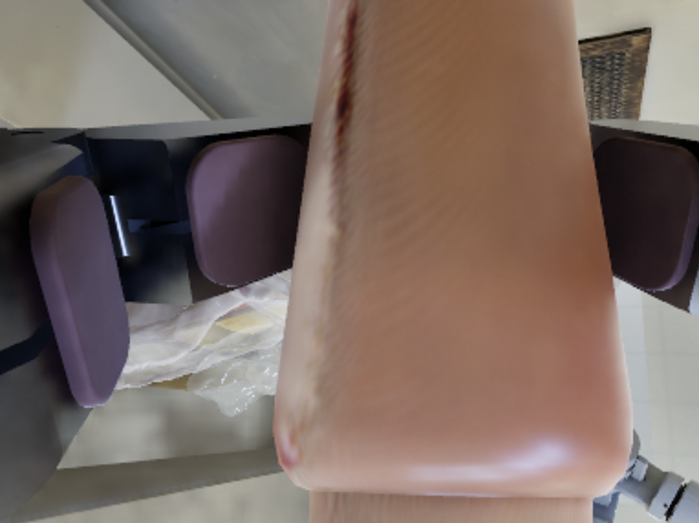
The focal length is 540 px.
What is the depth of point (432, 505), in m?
0.080
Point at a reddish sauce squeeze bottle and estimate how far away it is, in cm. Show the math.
Position in the image: (436, 134)
Endpoints: (294, 249), (607, 249)
Size in pixels = 607 - 294 = 313 px
True size: about 5.8 cm
Distance from the camera = focal length * true size / size in pixels = 540 * 5.8 / 313 = 10.0 cm
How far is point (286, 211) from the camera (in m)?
0.120
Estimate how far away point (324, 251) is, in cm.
9.5
